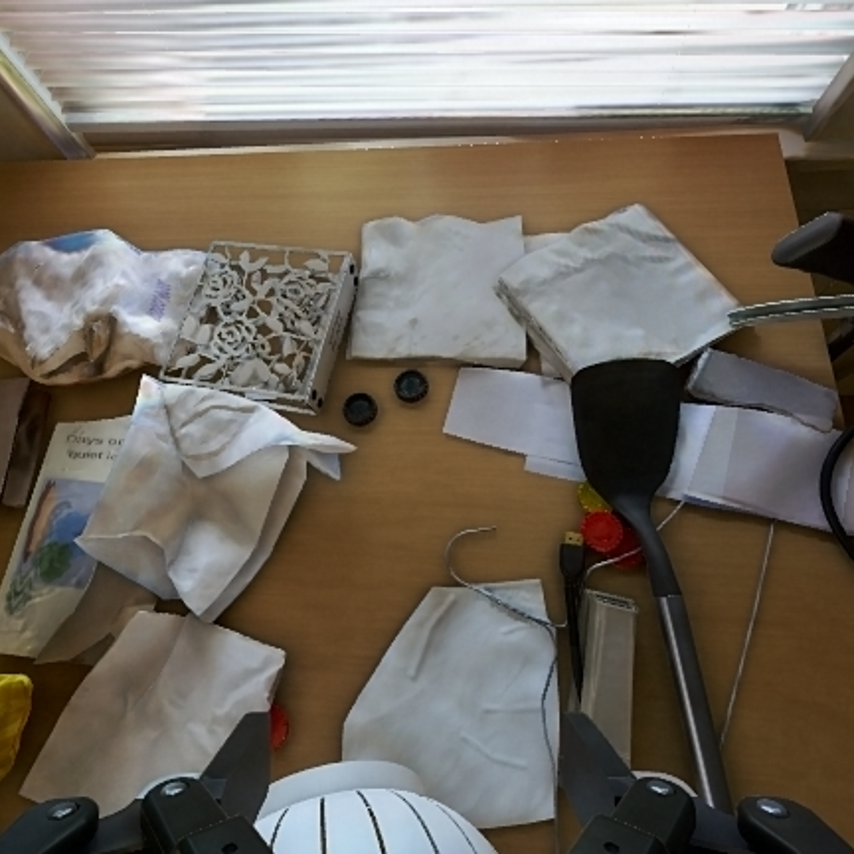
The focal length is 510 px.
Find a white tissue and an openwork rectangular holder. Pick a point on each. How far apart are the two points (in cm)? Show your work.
White tissue: pixel (429, 706), depth ~ 38.3 cm
Openwork rectangular holder: pixel (333, 319), depth ~ 46.7 cm
Gap in the image plane ~ 32.2 cm
Depth gap = 46.7 - 38.3 = 8.4 cm
Total distance = sqrt(gap in the image plane**2 + depth gap**2) = sqrt(32.2**2 + 8.4**2) = 33.3 cm
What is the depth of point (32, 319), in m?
0.478
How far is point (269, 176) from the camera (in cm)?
57.9
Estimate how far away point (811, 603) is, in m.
0.384
